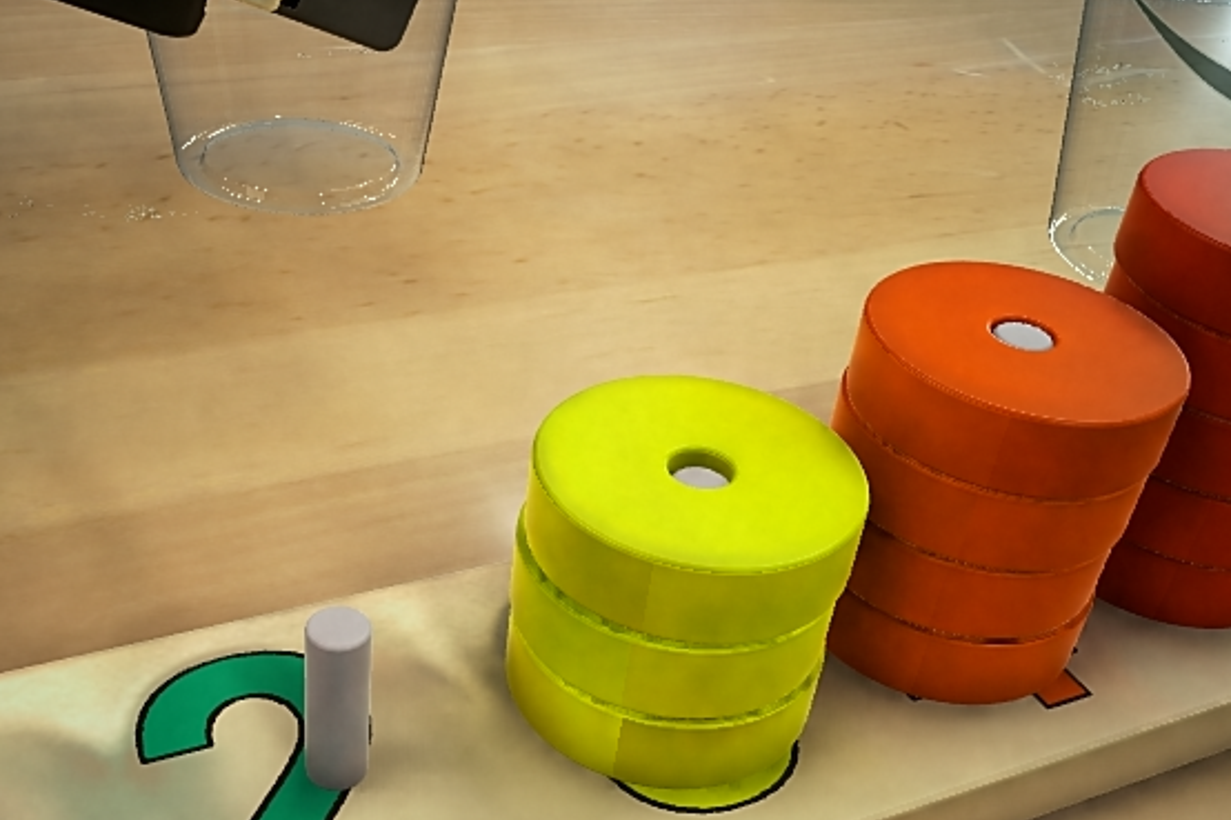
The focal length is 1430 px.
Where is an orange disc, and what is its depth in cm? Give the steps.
Location: (909, 394)
Endpoints: (855, 338), (1175, 422)
Apparent size = √((1175 − 855)² + (422 − 338)²) = 331 px
Physical size ≈ 3.5 cm
Depth = focal length × physical size / apparent size = 1430 × 3.5 / 331 = 15.1 cm
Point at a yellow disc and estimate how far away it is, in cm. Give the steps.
Location: (754, 561)
Endpoints: (529, 482), (859, 537)
Apparent size = √((859 − 529)² + (537 − 482)²) = 335 px
Physical size ≈ 3.5 cm
Depth = focal length × physical size / apparent size = 1430 × 3.5 / 335 = 14.9 cm
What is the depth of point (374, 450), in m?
0.226
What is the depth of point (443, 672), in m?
0.171
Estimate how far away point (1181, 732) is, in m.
0.179
